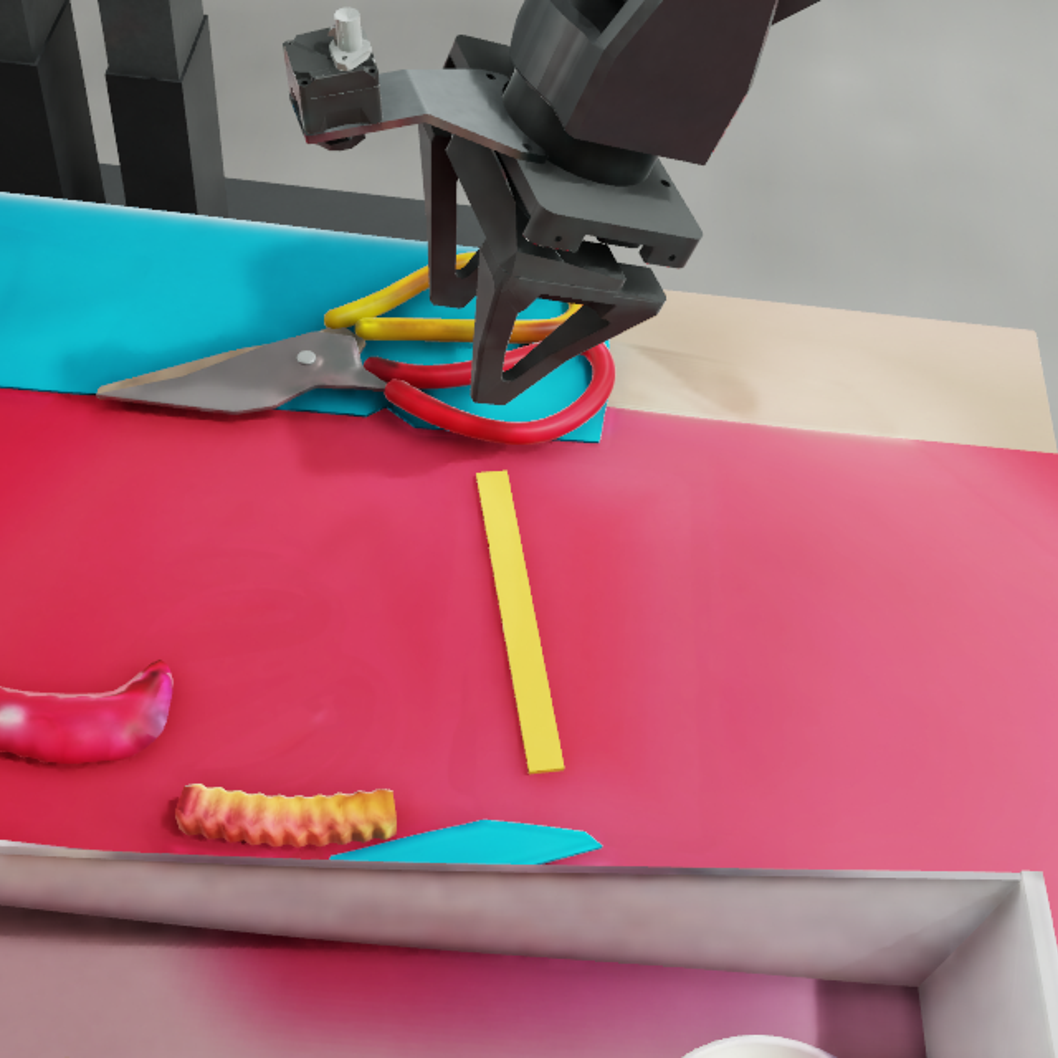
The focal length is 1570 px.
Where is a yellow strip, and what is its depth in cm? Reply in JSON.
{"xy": [498, 505], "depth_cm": 62.6}
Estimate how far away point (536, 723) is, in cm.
56.2
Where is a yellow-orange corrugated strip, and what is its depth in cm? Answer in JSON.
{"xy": [215, 804], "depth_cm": 52.0}
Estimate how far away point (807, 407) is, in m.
0.682
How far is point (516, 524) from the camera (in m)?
0.620
